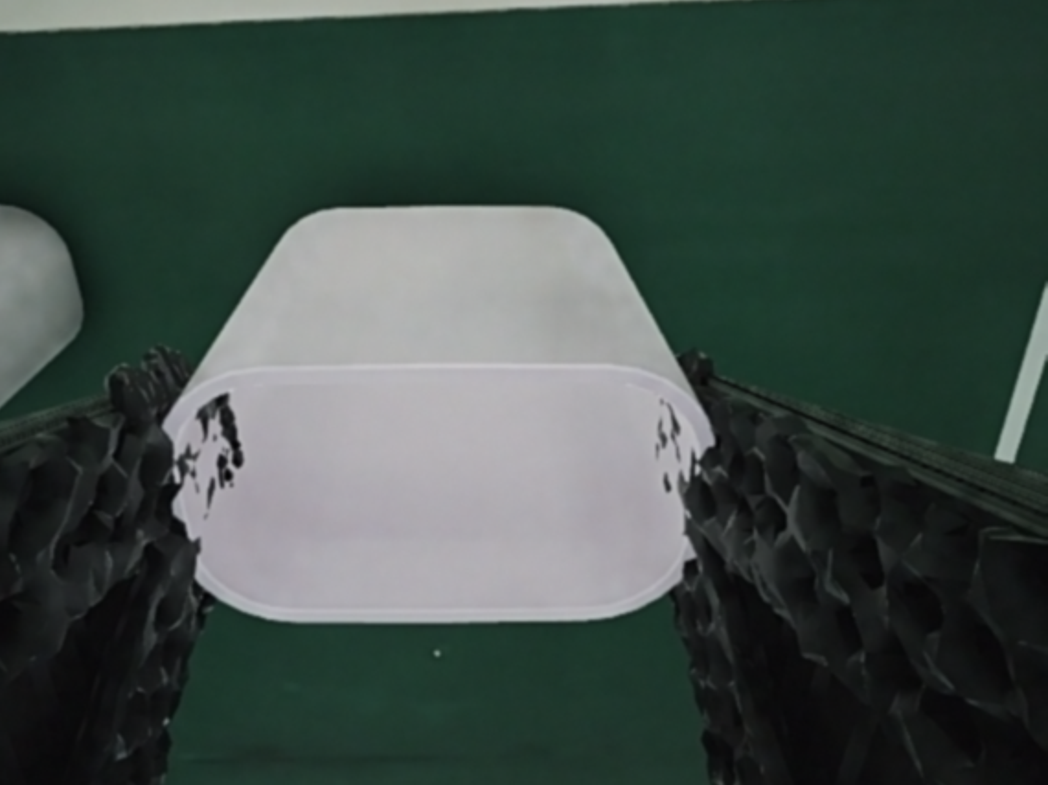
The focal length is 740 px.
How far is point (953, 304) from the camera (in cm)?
12.8
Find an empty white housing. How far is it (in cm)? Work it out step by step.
Position in the image: (374, 335)
Edges: (167, 414), (706, 414)
Size in pixels = 706 - 167 = 539 px
Real size ≈ 4.4 cm
Depth = focal length × real size / size in pixels = 740 × 4.4 / 539 = 6.0 cm
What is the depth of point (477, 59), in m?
0.113
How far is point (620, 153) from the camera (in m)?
0.118
